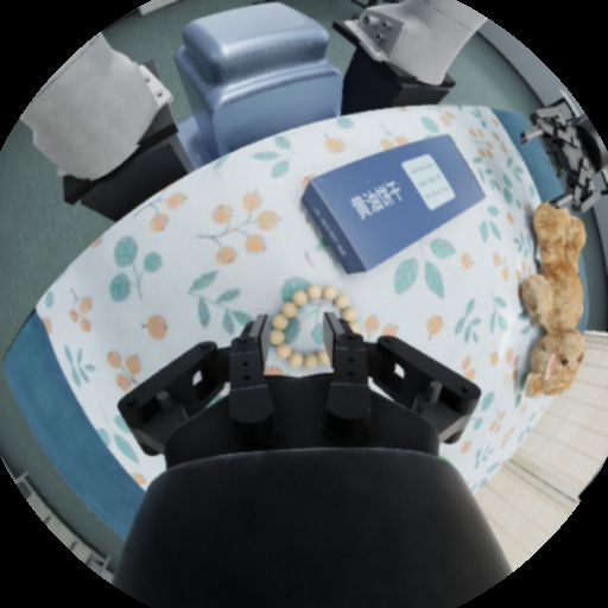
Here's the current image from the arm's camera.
- gripper line-up move for the brown teddy bear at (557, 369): 42.5 cm right, 10.5 cm down.
- gripper line-up move for the wooden bead bracelet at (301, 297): 0.5 cm right, 0.5 cm up.
- gripper line-up move for the surface at (132, 387): 18.2 cm left, 8.4 cm down.
